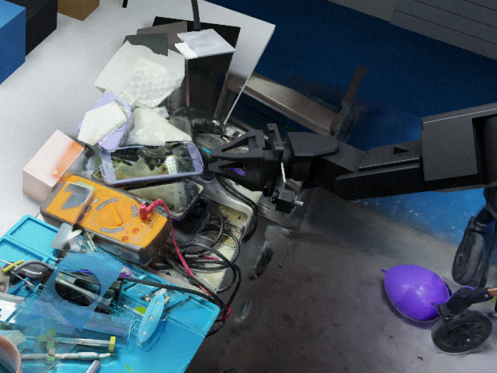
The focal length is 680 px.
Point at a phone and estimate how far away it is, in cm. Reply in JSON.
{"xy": [143, 167], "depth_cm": 101.7}
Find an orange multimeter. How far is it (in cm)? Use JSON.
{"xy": [99, 200], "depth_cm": 97.1}
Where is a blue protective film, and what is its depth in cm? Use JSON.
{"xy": [71, 312], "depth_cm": 82.2}
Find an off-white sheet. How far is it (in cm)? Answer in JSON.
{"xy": [139, 131], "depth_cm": 105.0}
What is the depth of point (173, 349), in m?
0.851
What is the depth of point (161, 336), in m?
0.862
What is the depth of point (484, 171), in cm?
93.0
